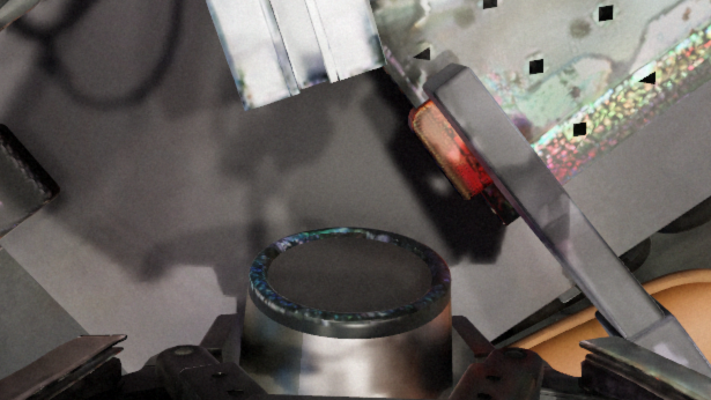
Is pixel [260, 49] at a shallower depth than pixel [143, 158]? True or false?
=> true
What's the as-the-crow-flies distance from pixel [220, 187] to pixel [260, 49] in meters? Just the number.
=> 0.069
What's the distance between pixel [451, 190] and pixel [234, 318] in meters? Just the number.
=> 0.088
